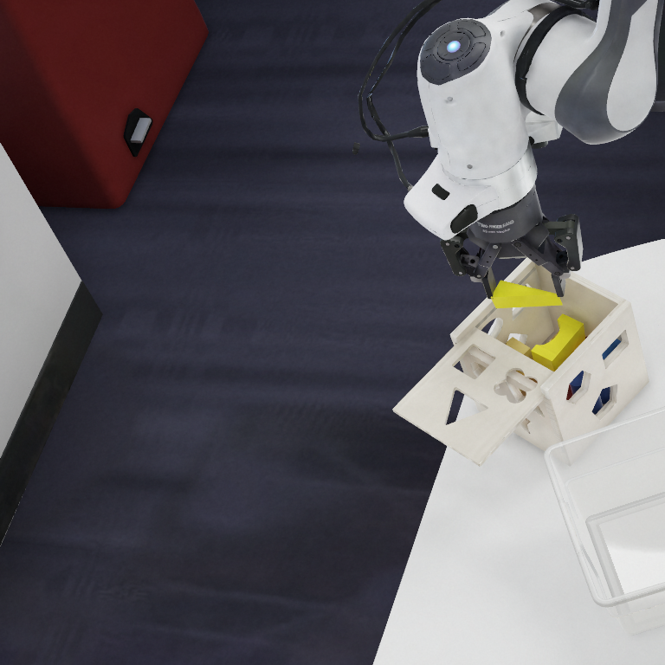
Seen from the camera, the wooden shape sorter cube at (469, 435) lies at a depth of 1.7m.
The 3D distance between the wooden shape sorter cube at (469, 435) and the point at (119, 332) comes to 1.6m.
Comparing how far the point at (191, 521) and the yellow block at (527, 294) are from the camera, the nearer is the yellow block at (527, 294).
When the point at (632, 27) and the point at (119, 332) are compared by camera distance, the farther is the point at (119, 332).
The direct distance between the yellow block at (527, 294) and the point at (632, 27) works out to 0.4m.
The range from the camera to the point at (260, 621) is 2.7m.
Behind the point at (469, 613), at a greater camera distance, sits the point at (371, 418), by 1.2m.
